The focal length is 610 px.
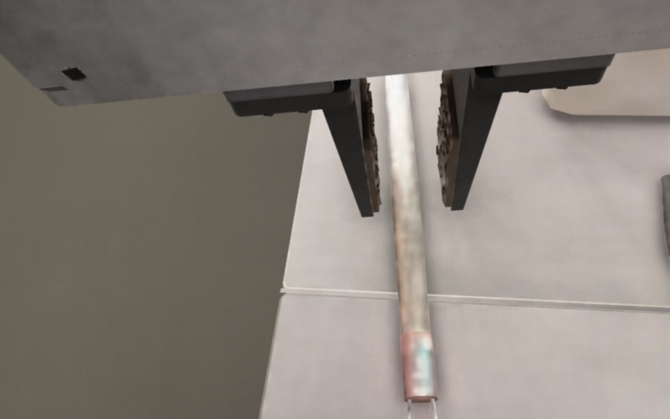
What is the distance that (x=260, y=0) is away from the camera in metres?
0.10

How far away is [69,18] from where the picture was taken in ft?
0.33

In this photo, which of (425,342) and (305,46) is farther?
(425,342)

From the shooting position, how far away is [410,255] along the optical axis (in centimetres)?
20.4

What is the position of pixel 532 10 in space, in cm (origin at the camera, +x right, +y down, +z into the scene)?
(3.4, -3.4, 10.3)

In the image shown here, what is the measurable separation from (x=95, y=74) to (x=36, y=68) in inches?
0.40

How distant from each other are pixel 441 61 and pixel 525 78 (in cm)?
2.2

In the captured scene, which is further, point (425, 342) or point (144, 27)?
point (425, 342)

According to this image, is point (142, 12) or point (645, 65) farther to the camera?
point (645, 65)

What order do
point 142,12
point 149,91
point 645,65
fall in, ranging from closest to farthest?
point 142,12, point 149,91, point 645,65

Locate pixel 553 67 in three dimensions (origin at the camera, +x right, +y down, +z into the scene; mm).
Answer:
(44, -29, 123)

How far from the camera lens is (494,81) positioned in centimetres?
12.7

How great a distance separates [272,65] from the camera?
115 millimetres

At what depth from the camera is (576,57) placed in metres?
0.12

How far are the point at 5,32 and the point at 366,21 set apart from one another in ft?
0.20

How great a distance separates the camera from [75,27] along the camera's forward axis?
104 mm

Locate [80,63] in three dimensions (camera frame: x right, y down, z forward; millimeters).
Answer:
(-47, -27, 112)

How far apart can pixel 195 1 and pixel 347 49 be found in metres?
0.03

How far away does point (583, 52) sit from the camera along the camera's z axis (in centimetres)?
11.4

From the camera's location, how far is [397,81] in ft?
0.80

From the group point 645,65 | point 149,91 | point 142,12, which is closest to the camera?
point 142,12
